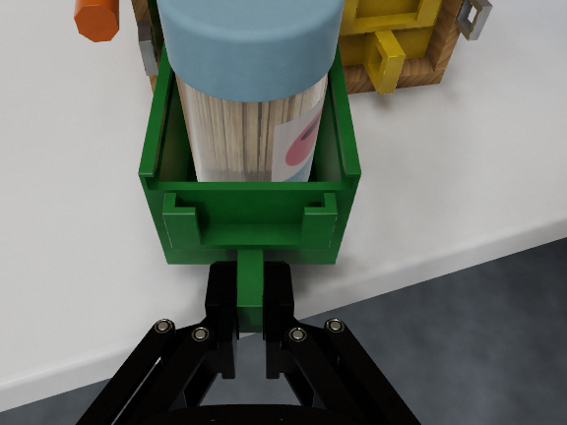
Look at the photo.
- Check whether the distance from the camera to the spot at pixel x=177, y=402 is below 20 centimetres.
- yes
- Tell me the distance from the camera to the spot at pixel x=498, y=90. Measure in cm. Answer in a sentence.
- The spot at pixel x=498, y=90 appears at a camera distance of 24.2 centimetres.
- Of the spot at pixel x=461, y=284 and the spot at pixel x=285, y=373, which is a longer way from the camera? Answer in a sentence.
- Of the spot at pixel x=461, y=284 and the spot at pixel x=285, y=373, the one farther from the camera is the spot at pixel x=461, y=284.
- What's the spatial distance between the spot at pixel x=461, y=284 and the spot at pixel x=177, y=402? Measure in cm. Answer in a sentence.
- The Euclidean distance from the spot at pixel x=461, y=284 to the spot at pixel x=177, y=402 measures 84.0 centimetres.
